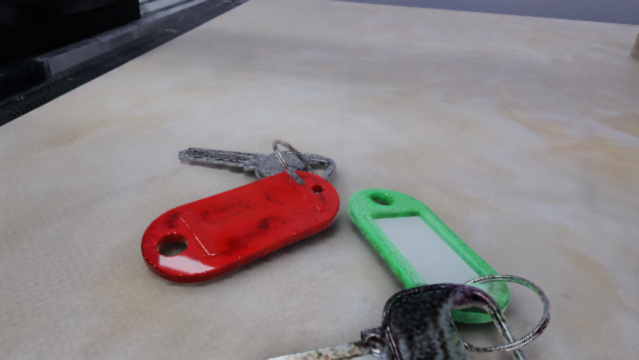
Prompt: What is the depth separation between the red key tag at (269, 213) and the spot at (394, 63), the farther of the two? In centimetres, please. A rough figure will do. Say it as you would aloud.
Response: Sixteen centimetres.

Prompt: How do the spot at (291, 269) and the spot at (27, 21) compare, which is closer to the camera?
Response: The spot at (291, 269).

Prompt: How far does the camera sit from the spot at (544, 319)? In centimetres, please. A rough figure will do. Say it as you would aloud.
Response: Seven centimetres.

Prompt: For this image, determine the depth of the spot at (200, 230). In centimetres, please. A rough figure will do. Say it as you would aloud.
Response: Ten centimetres.

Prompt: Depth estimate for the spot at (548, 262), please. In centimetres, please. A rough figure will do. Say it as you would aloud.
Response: Eleven centimetres.

